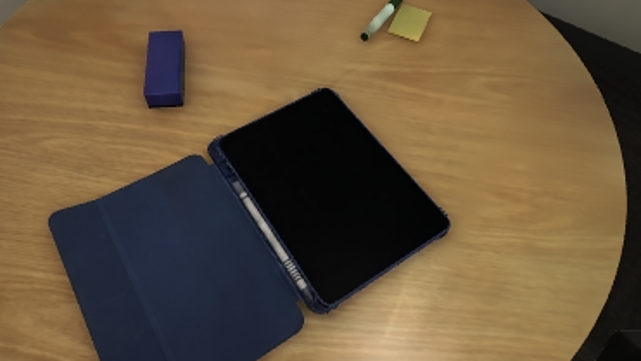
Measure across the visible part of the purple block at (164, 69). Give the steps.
Physical span ≈ 5.5 cm
Opposite edges: (145, 69), (184, 69)
Span in pixels = 184 - 145 = 39 px
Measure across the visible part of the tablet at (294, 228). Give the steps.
Physical span ≈ 39.8 cm
Opposite edges: (86, 325), (409, 175)
Span in pixels = sqrt((409 - 86)^2 + (325 - 175)^2) = 356 px
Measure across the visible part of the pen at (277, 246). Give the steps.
Physical span ≈ 16.6 cm
Opposite edges: (235, 181), (312, 300)
Span in pixels = sqrt((312 - 235)^2 + (300 - 181)^2) = 142 px
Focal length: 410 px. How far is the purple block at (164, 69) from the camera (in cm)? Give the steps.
Distance = focal length * physical span / span in pixels = 410 * 5.5 / 39 = 57.8 cm
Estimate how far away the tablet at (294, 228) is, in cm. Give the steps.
Distance = focal length * physical span / span in pixels = 410 * 39.8 / 356 = 45.8 cm
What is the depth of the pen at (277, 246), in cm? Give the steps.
Distance = focal length * physical span / span in pixels = 410 * 16.6 / 142 = 47.9 cm
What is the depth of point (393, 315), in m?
0.44
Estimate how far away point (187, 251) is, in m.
0.47
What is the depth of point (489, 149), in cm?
54.4
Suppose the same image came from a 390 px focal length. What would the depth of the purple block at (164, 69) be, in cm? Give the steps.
Distance = focal length * physical span / span in pixels = 390 * 5.5 / 39 = 55.0 cm
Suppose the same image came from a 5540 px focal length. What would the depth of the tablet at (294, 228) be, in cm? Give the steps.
Distance = focal length * physical span / span in pixels = 5540 * 39.8 / 356 = 619.4 cm
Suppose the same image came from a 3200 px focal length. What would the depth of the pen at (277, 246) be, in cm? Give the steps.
Distance = focal length * physical span / span in pixels = 3200 * 16.6 / 142 = 374.1 cm
